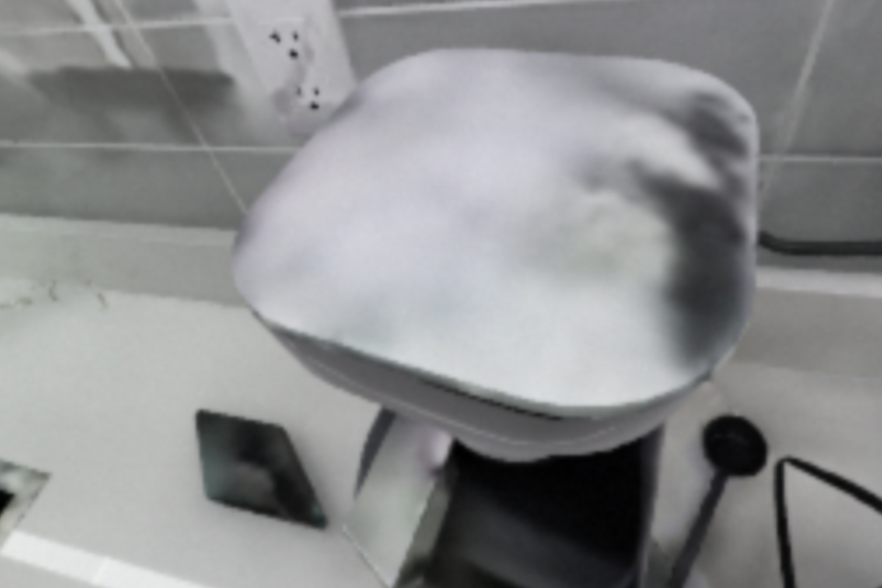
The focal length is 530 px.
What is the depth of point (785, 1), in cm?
25.0
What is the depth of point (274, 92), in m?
0.352
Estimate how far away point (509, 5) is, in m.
0.282
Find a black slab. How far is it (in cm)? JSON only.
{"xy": [278, 488], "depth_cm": 41.3}
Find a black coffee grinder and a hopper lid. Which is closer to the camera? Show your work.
Black coffee grinder: pixel (572, 512), depth: about 18.0 cm
Hopper lid: pixel (547, 274), depth: about 10.4 cm
Comparison: 10.4 < 18.0
Closer: hopper lid
